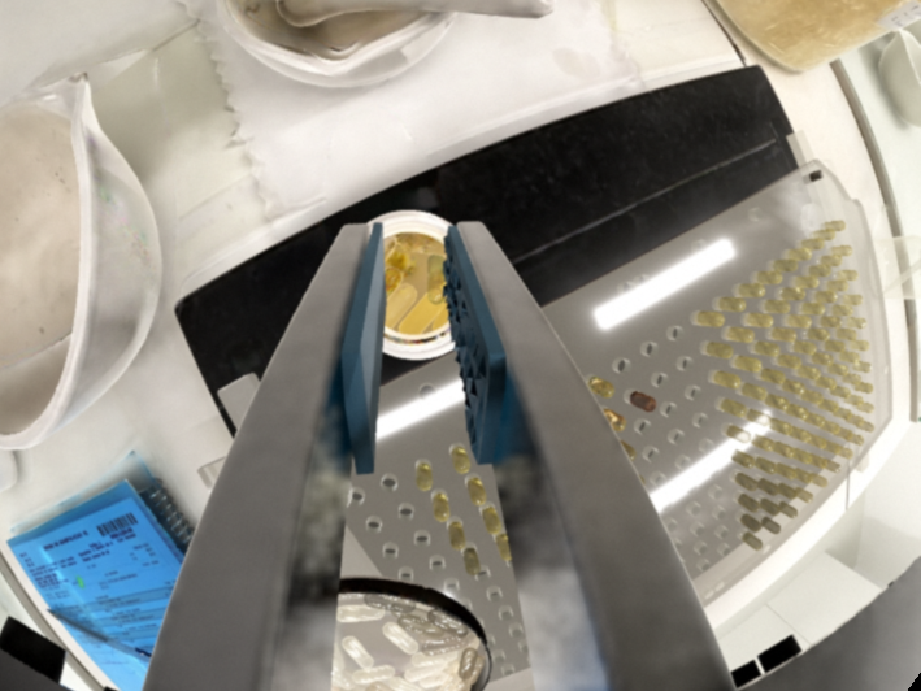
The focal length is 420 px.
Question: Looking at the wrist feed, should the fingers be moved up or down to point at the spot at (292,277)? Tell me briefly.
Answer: Down, in its own frame.

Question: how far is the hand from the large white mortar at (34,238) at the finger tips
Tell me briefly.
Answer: About 259 mm straight-line.

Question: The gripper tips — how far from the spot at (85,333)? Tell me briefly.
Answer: 125 mm away.

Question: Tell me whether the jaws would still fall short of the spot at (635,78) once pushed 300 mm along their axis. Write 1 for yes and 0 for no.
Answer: 0

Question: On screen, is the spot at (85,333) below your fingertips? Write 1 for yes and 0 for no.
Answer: 1.

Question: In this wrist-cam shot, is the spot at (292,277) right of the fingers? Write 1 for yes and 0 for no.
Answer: 0

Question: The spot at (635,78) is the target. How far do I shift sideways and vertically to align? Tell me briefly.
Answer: 139 mm to the right and 66 mm up.

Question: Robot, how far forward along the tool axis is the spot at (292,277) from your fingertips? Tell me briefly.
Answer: Something like 88 mm.

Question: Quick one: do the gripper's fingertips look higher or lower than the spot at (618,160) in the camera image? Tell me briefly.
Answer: In the camera image, the gripper's fingertips appear lower than the spot at (618,160).

